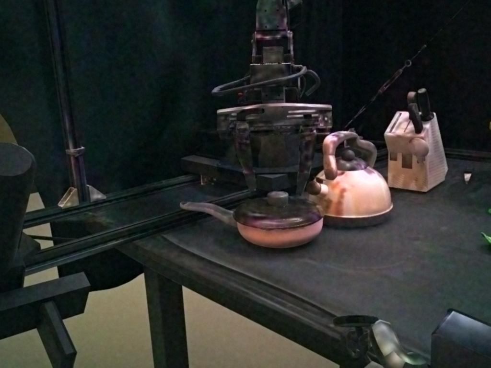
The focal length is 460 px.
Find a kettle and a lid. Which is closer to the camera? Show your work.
Kettle: at (344, 192), depth ≈ 63.0 cm
Lid: at (271, 218), depth ≈ 55.7 cm
Depths: 55.7 < 63.0
Closer: lid
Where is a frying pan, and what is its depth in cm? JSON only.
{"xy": [264, 239], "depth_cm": 56.0}
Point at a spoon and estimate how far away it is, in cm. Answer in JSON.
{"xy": [418, 148], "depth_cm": 72.0}
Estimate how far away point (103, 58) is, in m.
0.749
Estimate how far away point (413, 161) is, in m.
0.778
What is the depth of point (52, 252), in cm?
55.4
